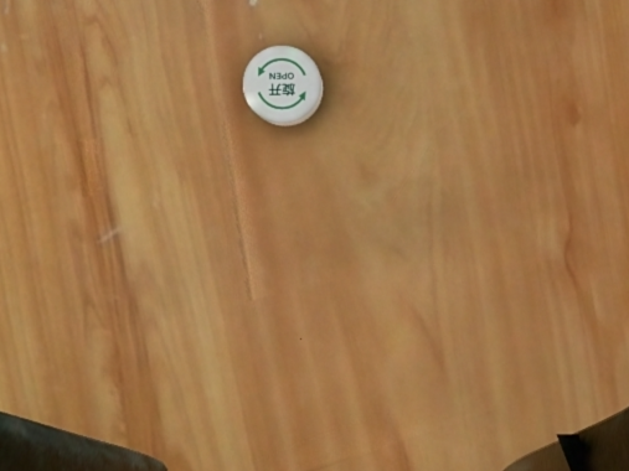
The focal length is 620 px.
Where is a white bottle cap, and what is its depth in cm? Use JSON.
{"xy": [277, 81], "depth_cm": 23.7}
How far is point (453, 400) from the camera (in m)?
0.258
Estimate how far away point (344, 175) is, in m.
0.254
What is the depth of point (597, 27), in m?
0.263
